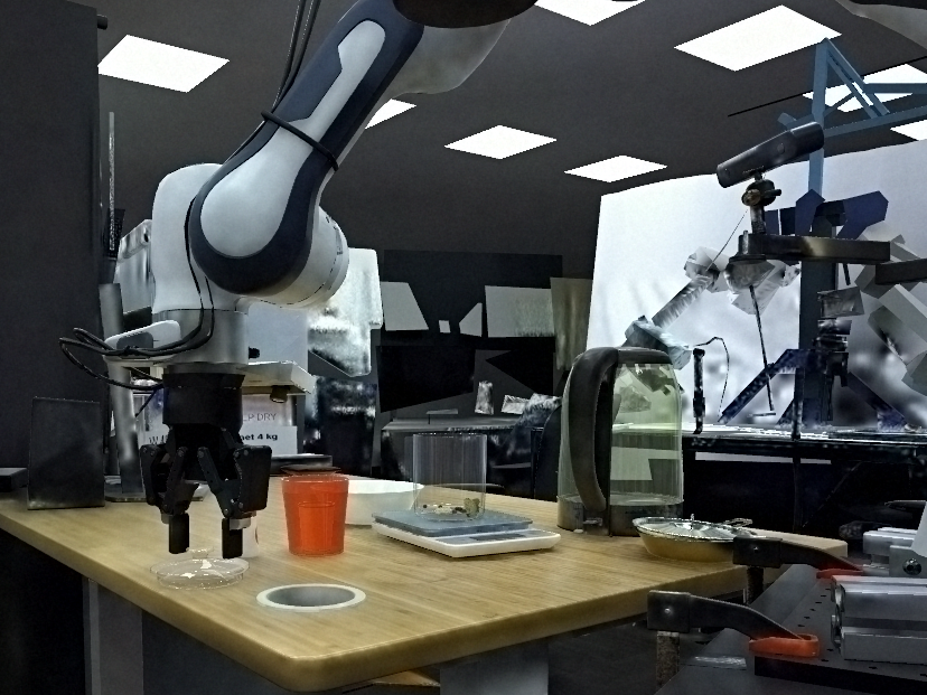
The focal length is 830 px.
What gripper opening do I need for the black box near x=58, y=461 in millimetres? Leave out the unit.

109

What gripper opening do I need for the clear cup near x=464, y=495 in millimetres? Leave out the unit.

85

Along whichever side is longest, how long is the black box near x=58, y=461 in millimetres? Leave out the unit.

171

